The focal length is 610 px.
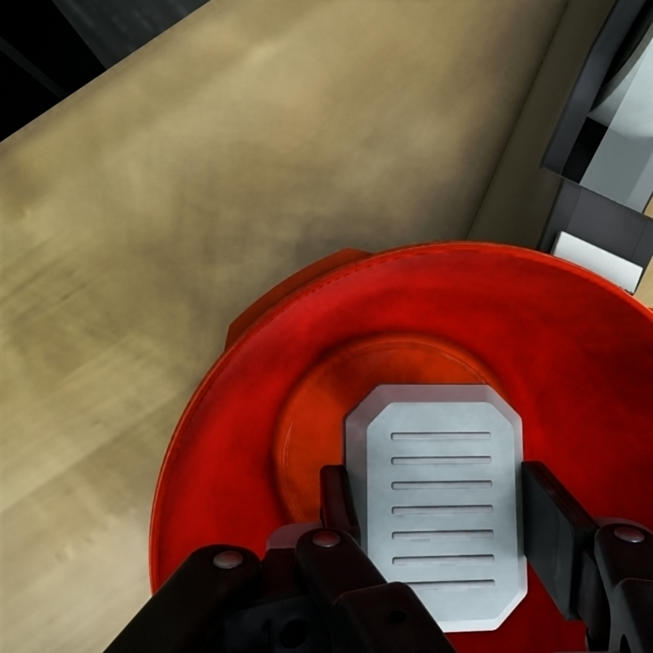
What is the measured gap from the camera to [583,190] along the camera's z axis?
156mm

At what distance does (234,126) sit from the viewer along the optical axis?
0.693 ft

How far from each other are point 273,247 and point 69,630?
15.3 centimetres

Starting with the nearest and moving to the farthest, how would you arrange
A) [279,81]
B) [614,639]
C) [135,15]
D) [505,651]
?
[614,639] < [505,651] < [279,81] < [135,15]

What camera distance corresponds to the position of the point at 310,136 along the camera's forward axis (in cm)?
21.2

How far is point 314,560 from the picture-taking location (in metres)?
0.110

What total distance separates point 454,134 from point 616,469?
12.1cm

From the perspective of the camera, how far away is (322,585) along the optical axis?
10.3 centimetres

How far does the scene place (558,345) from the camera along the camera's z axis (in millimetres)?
182

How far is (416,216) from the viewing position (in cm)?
21.5

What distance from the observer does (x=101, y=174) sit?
0.689 feet

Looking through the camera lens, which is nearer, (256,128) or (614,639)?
(614,639)

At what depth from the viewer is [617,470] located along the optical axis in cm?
18.2

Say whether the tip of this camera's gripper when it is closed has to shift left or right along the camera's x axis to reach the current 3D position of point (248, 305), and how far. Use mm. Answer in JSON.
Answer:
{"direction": "left", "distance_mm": 55}

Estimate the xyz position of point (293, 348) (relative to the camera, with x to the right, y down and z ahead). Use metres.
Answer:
(-0.010, 0.007, 0.193)

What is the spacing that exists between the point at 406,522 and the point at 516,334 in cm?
7.4

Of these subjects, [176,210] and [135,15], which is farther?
[135,15]

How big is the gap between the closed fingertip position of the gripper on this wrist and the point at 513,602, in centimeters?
3.3

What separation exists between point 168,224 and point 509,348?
4.83 inches

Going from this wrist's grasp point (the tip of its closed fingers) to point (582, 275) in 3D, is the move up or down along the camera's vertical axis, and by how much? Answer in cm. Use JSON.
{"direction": "up", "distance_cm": 5.7}

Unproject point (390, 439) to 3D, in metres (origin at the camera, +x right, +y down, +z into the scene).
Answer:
(0.016, 0.028, 0.153)

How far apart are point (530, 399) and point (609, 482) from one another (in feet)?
0.121

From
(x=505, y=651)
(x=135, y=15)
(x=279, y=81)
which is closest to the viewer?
(x=505, y=651)

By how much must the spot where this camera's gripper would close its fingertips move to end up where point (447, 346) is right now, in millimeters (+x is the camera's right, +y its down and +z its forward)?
(14, -39, 47)

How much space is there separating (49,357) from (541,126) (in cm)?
17.8

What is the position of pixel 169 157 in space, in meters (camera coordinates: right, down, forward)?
(-0.054, -0.058, 0.211)
